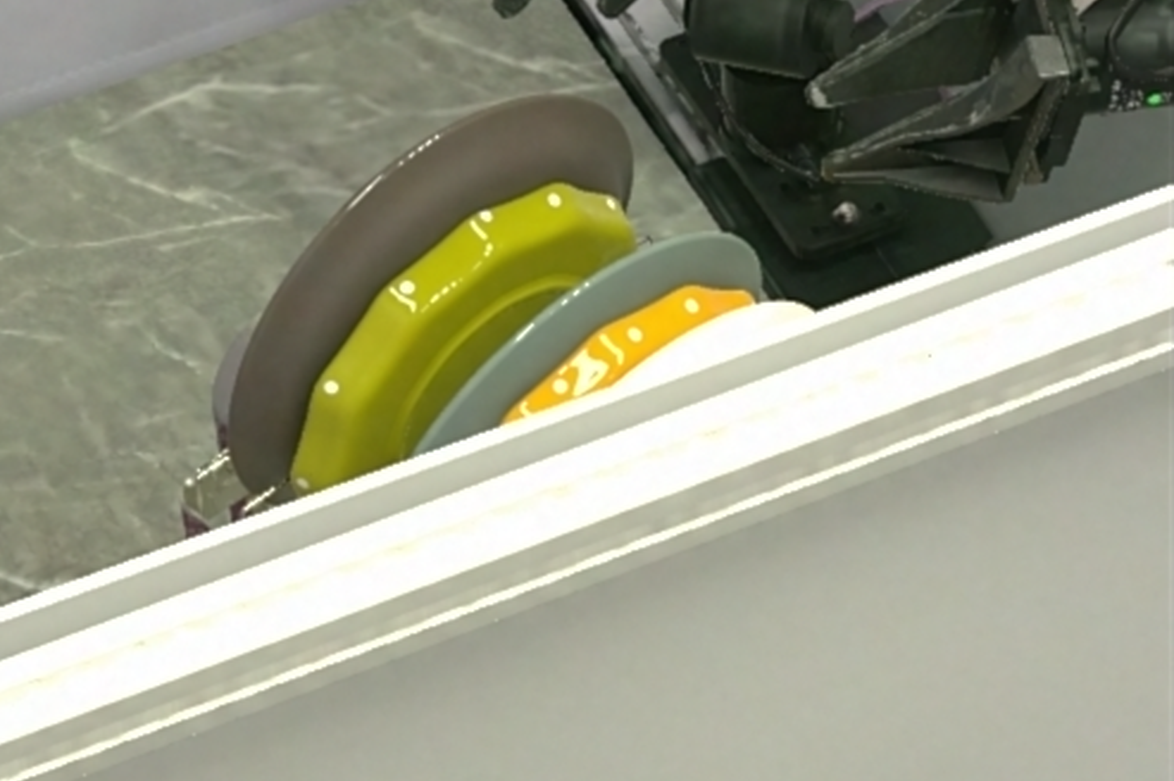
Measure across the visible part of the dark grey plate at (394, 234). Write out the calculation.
Physical span ≈ 21.5 cm
Opposite edges: (228, 407), (609, 109)
Span in the image = √((609 - 228)² + (407 - 109)²) = 484 px
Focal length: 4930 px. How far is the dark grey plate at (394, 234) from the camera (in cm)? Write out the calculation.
Depth = focal length · physical span / span in the image = 4930 · 21.5 / 484 = 219.0 cm
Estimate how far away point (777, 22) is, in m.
2.707
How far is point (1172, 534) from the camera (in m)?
1.660
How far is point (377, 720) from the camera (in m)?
1.564
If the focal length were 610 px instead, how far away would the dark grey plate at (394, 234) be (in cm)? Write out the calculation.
Depth = focal length · physical span / span in the image = 610 · 21.5 / 484 = 27.1 cm
